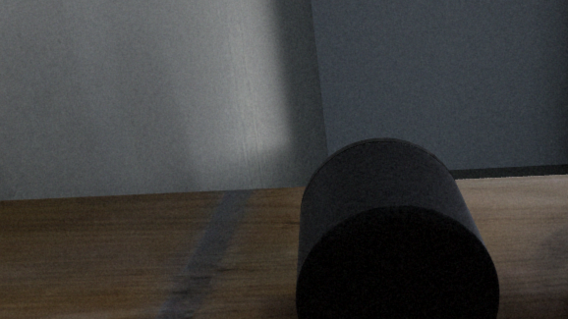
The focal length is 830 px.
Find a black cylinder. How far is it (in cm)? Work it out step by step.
Location: (382, 234)
Edge pixels: (295, 308), (475, 224)
Apparent span = √((475 − 295)² + (308 − 224)²) = 199 px
Actual span ≈ 7.6 cm
Distance = focal length × actual span ÷ apparent span = 830 × 7.6 ÷ 199 = 31.7 cm
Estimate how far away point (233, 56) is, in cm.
165.7
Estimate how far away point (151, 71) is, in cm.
113.1
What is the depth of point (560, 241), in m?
0.455
